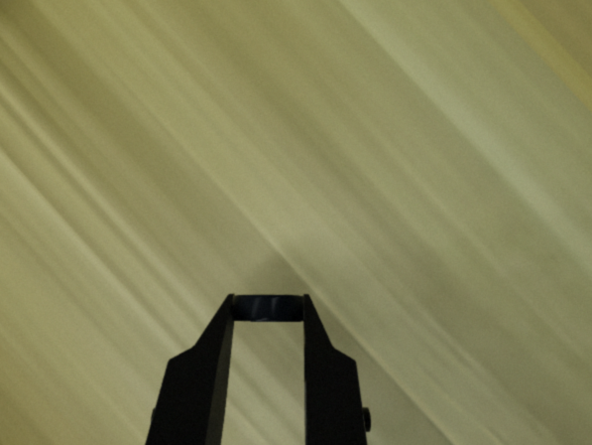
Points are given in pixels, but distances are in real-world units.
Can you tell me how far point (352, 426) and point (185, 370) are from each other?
0.136ft

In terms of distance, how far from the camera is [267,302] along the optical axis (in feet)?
0.436

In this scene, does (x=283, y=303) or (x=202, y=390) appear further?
(x=283, y=303)

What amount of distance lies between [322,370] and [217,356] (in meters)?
0.027

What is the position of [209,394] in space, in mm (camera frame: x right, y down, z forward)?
(-20, 40, 104)

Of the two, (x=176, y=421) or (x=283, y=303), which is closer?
(x=176, y=421)

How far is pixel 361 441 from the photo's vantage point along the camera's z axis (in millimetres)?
95

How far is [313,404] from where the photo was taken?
102 mm

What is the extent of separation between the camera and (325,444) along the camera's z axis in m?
0.094

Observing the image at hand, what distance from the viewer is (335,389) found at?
10.5 centimetres

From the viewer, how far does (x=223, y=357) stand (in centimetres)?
12.1

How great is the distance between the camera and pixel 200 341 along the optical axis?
12.0cm

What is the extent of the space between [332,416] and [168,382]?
39mm

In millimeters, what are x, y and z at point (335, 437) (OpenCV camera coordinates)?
(8, 46, 95)

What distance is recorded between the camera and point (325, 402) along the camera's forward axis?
10.3cm

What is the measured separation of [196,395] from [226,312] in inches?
1.26
